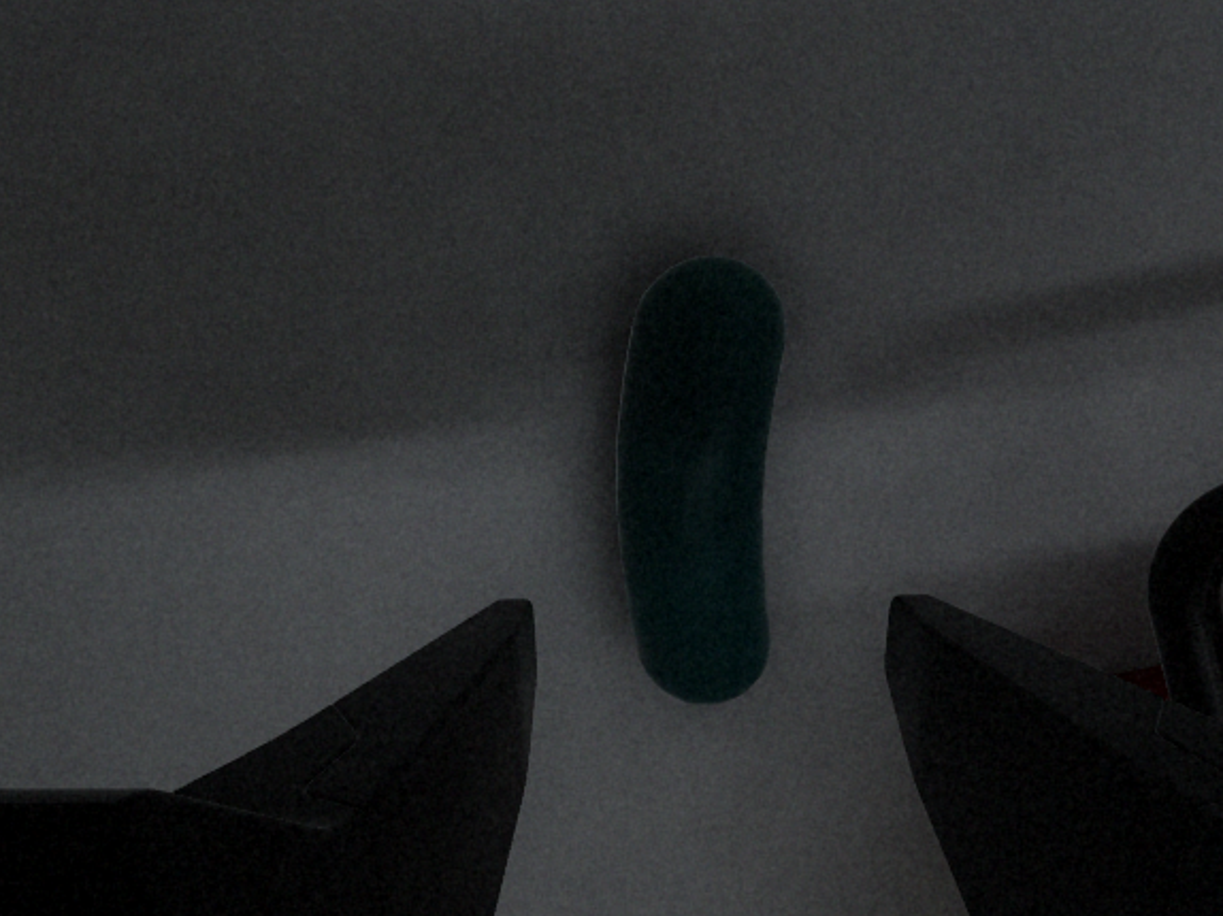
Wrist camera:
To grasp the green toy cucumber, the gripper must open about 0.023 metres.
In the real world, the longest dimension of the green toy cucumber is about 0.072 metres.
